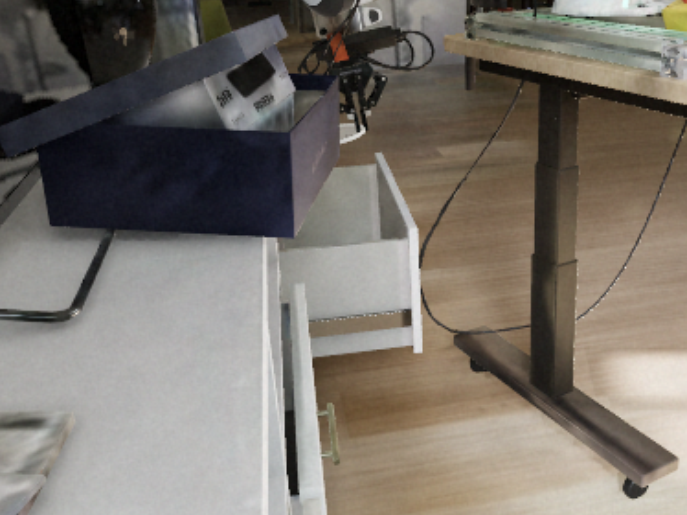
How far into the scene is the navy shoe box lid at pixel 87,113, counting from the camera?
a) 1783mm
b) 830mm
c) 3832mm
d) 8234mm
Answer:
b)
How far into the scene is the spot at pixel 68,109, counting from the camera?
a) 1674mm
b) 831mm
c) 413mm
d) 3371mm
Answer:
b)
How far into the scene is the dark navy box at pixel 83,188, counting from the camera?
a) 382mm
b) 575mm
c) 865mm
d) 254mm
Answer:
c)
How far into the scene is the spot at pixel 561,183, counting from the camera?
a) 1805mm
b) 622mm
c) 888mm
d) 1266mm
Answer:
d)
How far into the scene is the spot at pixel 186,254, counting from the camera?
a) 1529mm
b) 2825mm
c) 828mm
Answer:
c)
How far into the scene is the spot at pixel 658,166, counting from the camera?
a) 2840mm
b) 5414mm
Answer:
a)
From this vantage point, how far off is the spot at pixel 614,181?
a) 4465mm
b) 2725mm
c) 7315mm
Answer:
b)
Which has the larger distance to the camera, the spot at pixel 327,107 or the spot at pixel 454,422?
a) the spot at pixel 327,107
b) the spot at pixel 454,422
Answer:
b)
